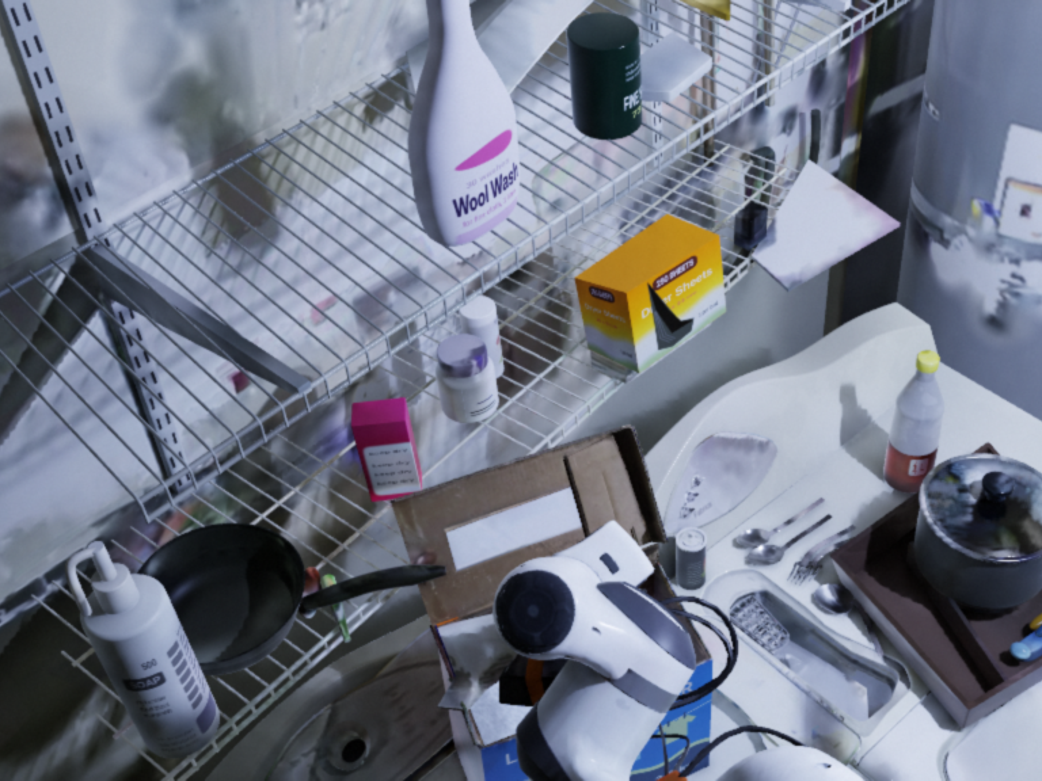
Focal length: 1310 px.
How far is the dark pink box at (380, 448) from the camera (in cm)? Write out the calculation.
Actual span: about 6.8 cm
Edge pixels: (358, 454), (415, 441)
Span in pixels = sqrt((415 - 358)^2 + (454 - 441)^2) = 58 px
Distance from the camera = focal length * actual span / span in pixels = 1310 * 6.8 / 58 = 153.6 cm
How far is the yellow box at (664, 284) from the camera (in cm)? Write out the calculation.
Actual span: about 21.7 cm
Edge pixels: (586, 339), (720, 246)
Span in pixels = sqrt((720 - 586)^2 + (339 - 246)^2) = 163 px
Distance from the camera = focal length * actual span / span in pixels = 1310 * 21.7 / 163 = 174.4 cm
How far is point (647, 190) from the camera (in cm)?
214.5
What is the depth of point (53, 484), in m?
1.470
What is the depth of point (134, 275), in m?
1.322
